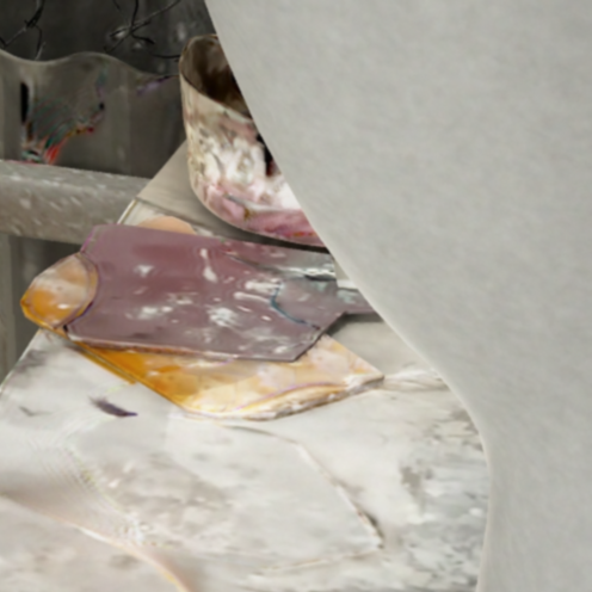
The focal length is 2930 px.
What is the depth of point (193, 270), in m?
1.385
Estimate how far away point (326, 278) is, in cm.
138.0
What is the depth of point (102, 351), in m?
1.325
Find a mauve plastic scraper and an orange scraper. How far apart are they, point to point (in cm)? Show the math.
Mauve plastic scraper: pixel (232, 321), depth ≈ 134.4 cm
Orange scraper: pixel (75, 277), depth ≈ 138.5 cm
Offset across the image ≈ 7.7 cm
Depth offset = 138.5 - 134.4 = 4.1 cm
Straight-line distance = √(offset across the image² + depth offset²) = √(7.7² + 4.1²) = 8.7 cm
